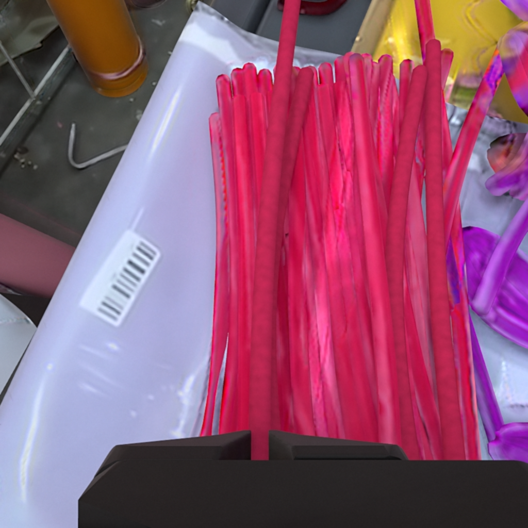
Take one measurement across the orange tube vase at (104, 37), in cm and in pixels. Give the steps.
Real span ≈ 10.2 cm
Opposite edges: (74, 54), (133, 23)
Apparent span = √((133 - 74)² + (54 - 23)²) = 67 px
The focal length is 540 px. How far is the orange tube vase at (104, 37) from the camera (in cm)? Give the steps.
Distance from the camera = focal length · real span / apparent span = 540 · 10.2 / 67 = 82.2 cm
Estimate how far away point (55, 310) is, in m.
0.221
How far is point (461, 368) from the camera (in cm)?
21.3
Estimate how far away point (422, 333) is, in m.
0.211
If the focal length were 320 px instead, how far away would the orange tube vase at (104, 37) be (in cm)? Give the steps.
Distance from the camera = focal length · real span / apparent span = 320 · 10.2 / 67 = 48.7 cm
